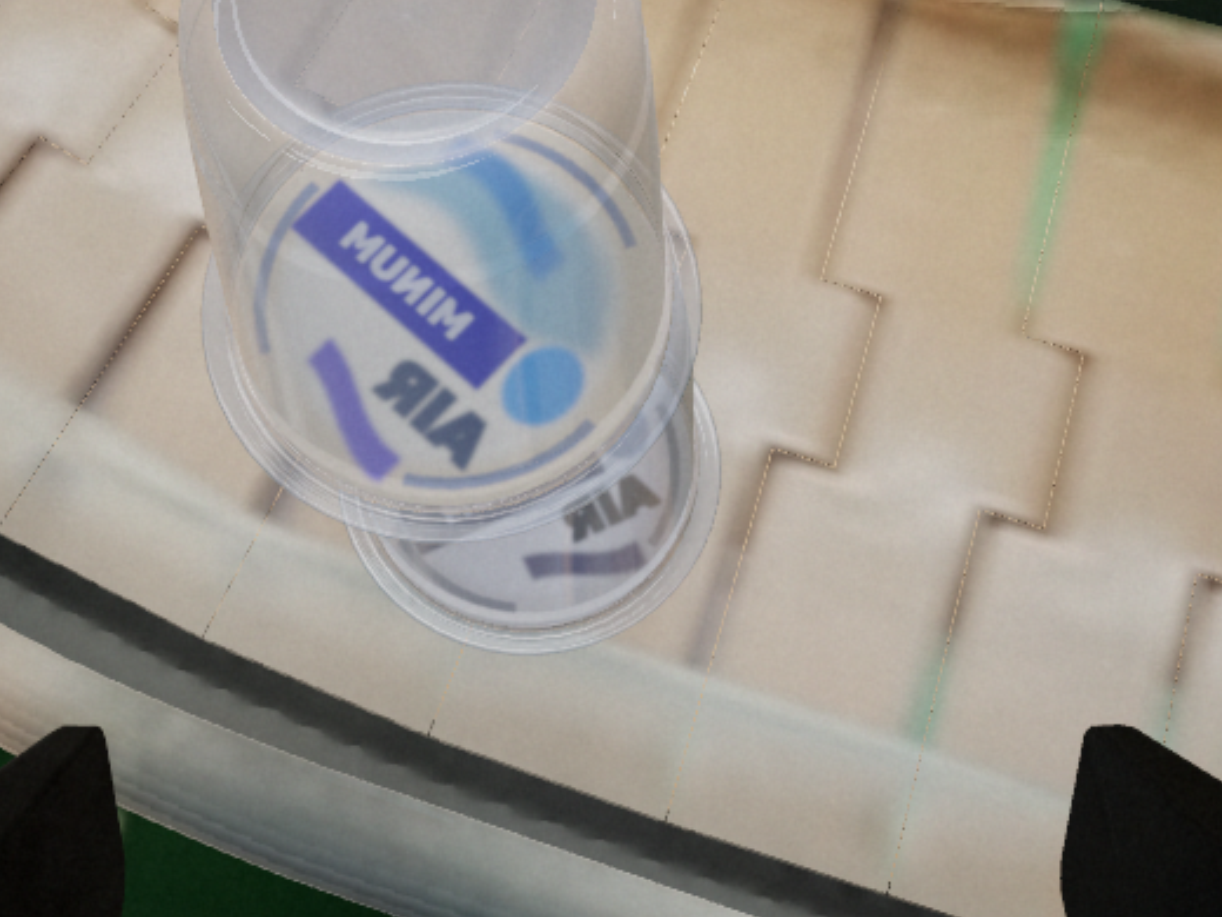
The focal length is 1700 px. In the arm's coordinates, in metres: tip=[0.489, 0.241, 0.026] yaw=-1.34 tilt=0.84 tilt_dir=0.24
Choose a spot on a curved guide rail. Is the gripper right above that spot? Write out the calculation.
Curved guide rail: pixel (215, 795)
Spot straight below the gripper: (571, 906)
Gap right in the picture ~ -0.050 m
Gap up in the picture ~ 0.014 m
Picture right, in the arm's axes = (cos(yaw), sin(yaw)) = (cos(-1.34), sin(-1.34)) = (0.229, -0.973)
Picture up, in the arm's axes = (-sin(yaw), cos(yaw)) = (0.973, 0.229)
Move = gap right * picture right + gap up * picture up = -0.050 * (0.229, -0.973) + 0.014 * (0.973, 0.229) = (0.002, 0.052) m
New position = tip + move = (0.489, 0.241) + (0.002, 0.052) = (0.491, 0.293) m
Length of the move = sqrt(0.002**2 + 0.052**2) = 0.052 m
Lined up (within 0.02 m)? 0.052 >= 0.02, so no
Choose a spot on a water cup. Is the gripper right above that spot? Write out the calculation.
Water cup: pixel (480, 74)
Spot straight below the gripper: (571, 906)
Gap right in the picture ~ -0.009 m
Gap up in the picture ~ 0.070 m
Picture right, in the arm's axes = (cos(yaw), sin(yaw)) = (cos(-1.34), sin(-1.34)) = (0.229, -0.973)
Picture up, in the arm's axes = (-sin(yaw), cos(yaw)) = (0.973, 0.229)
Move = gap right * picture right + gap up * picture up = -0.009 * (0.229, -0.973) + 0.070 * (0.973, 0.229) = (0.066, 0.025) m
New position = tip + move = (0.489, 0.241) + (0.066, 0.025) = (0.555, 0.266) m
Length of the move = sqrt(0.066**2 + 0.025**2) = 0.071 m
Lined up (within 0.02 m)? 0.071 >= 0.02, so no
